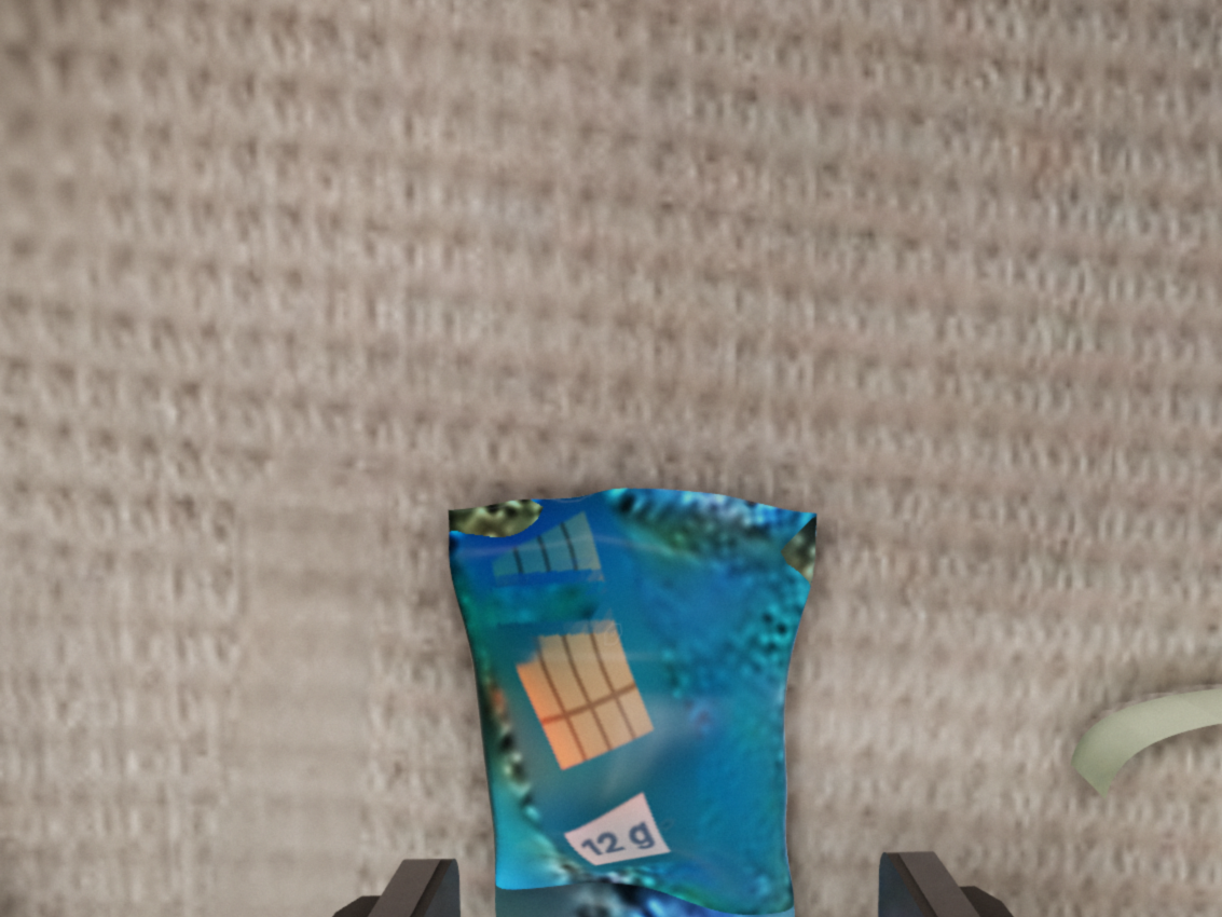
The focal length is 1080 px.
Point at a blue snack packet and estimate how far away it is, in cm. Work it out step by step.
Position in the image: (562, 612)
Endpoints: (480, 729), (784, 743)
Size in pixels = sqrt((784 - 480)**2 + (743 - 729)**2) = 304 px
Real size ~ 5.4 cm
Distance from the camera = focal length * real size / size in pixels = 1080 * 5.4 / 304 = 19.2 cm
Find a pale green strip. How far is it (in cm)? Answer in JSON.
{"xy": [1155, 717], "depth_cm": 20.1}
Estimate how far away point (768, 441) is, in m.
0.20
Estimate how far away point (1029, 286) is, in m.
0.20
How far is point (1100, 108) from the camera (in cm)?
20.0
